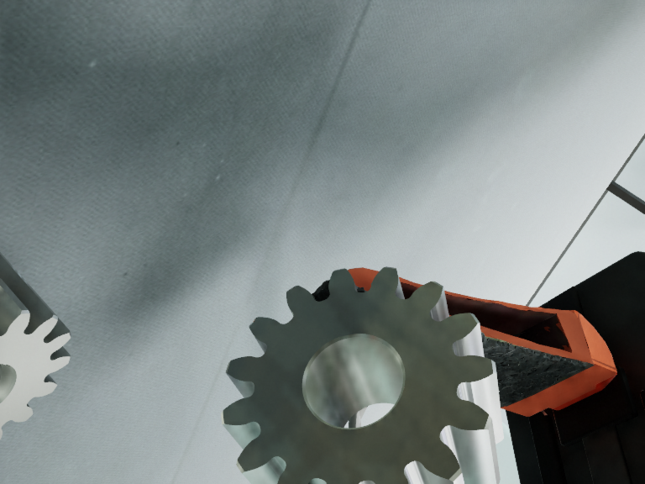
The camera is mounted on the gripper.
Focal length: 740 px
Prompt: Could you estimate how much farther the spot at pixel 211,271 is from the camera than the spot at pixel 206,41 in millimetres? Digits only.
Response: 74

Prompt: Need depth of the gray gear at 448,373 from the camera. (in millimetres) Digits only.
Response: 109

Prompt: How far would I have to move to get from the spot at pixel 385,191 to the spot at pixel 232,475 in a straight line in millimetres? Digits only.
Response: 199

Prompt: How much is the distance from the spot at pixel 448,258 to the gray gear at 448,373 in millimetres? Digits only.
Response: 375

